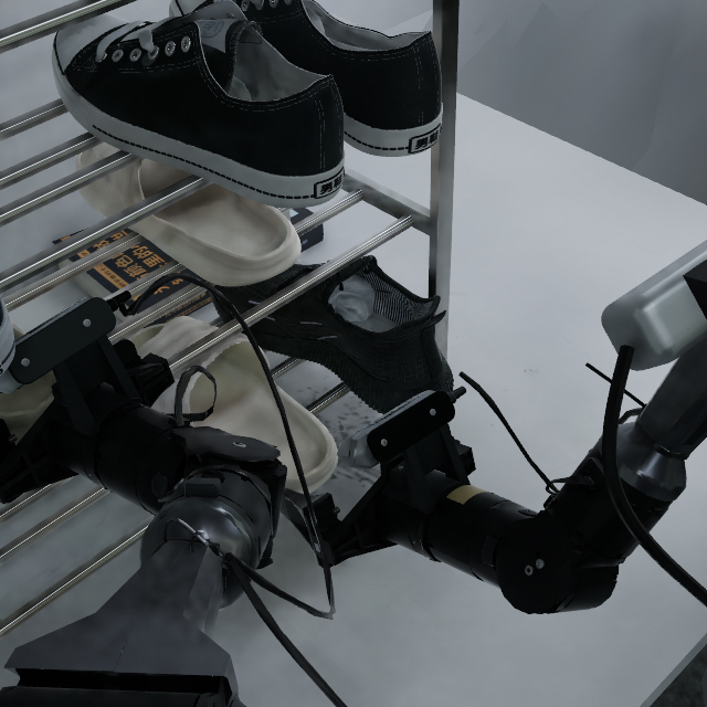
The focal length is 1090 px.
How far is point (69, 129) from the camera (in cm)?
118.9
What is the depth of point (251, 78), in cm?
76.5
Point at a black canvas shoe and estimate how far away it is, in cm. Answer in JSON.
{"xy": [181, 97], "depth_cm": 72.0}
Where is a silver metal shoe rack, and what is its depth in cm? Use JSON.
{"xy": [443, 185], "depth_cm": 91.1}
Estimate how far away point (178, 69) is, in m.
0.720
